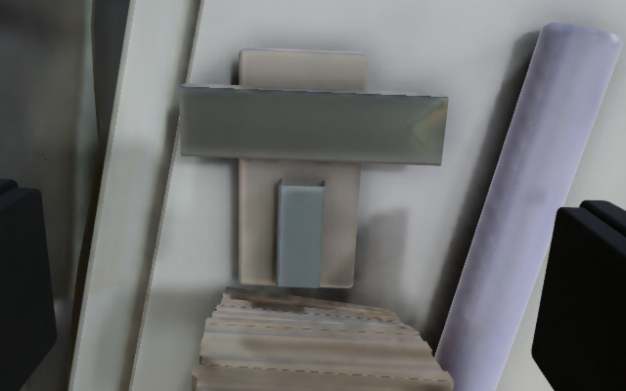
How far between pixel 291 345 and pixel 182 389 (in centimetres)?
5.2

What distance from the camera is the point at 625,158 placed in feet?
0.406

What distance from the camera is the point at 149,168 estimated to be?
13.3 centimetres

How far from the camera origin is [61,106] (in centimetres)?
14.1

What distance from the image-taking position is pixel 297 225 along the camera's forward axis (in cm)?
11.2

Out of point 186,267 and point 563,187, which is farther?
point 186,267

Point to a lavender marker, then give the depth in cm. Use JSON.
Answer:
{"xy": [496, 280], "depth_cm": 11.6}

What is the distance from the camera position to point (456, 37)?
11.6 cm

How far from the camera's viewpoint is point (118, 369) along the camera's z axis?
150 millimetres

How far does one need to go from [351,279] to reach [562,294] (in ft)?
0.186

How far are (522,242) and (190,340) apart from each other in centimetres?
8.0

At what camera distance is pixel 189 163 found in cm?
12.4

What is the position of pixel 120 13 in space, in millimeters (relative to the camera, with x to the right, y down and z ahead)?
(-134, -127, 393)

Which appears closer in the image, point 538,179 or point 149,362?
point 538,179

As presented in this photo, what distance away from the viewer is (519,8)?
11.4 centimetres

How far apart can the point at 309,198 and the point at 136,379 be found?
6.9 centimetres

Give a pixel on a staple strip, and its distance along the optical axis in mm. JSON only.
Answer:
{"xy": [303, 201], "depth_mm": 111}

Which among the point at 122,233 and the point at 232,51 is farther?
the point at 122,233

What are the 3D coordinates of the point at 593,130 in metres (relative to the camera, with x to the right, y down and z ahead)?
(0.060, -0.014, 0.122)
